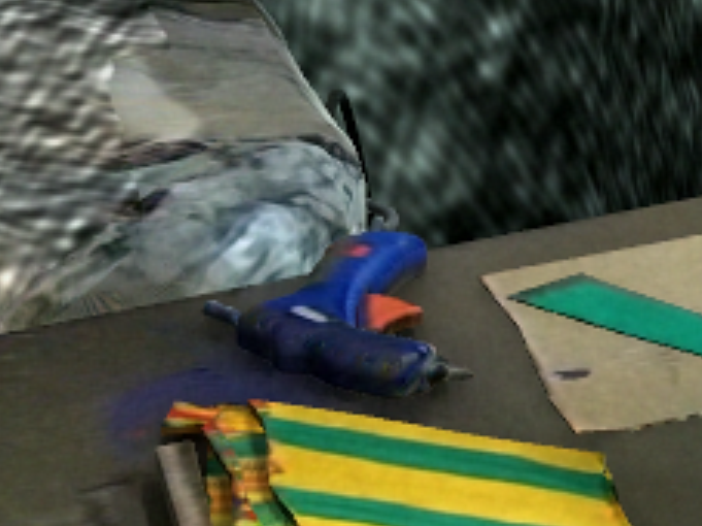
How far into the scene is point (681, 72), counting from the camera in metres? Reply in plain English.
I'd say 3.96 meters.
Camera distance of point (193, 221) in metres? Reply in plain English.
Around 3.75 meters.
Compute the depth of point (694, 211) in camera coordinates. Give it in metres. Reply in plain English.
I'd estimate 3.79 meters.
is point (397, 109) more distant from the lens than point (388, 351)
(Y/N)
Y
